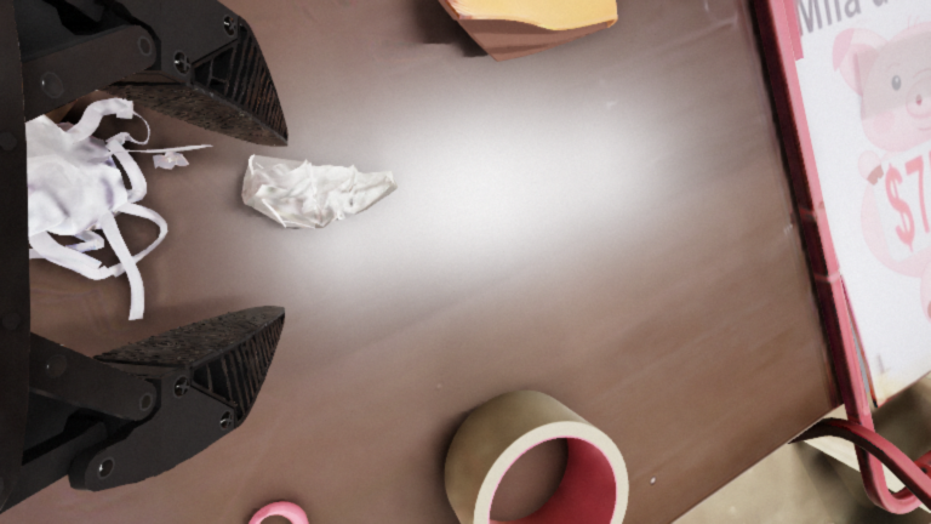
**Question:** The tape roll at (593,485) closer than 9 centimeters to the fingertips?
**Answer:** No.

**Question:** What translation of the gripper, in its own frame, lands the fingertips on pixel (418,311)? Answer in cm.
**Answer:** Right: 3.9 centimeters, down: 4.7 centimeters and forward: 8.1 centimeters.

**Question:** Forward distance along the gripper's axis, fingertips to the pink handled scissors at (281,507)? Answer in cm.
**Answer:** 4.4 centimeters.

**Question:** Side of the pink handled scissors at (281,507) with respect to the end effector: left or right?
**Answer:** Left.

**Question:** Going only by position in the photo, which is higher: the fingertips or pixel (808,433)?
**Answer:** The fingertips.

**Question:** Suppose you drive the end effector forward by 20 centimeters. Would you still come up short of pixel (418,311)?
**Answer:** No.

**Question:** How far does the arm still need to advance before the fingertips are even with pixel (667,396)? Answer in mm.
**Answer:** 158 millimeters.

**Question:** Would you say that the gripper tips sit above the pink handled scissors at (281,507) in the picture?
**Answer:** Yes.

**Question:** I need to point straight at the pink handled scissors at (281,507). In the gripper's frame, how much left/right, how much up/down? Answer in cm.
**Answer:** Left: 2.6 centimeters and down: 14.5 centimeters.

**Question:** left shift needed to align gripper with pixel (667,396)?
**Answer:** No.

